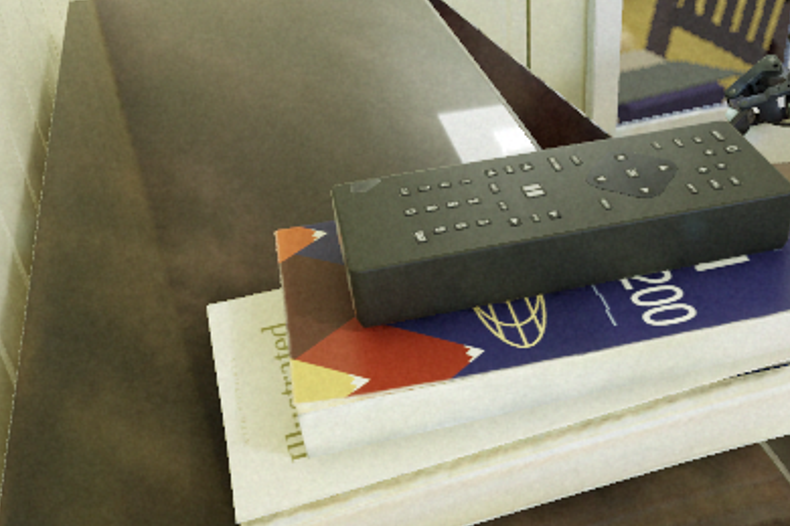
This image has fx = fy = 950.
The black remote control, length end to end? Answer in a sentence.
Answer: I'd say 156 mm.
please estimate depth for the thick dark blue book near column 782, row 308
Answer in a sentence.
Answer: It's roughly 313 mm from the lens.
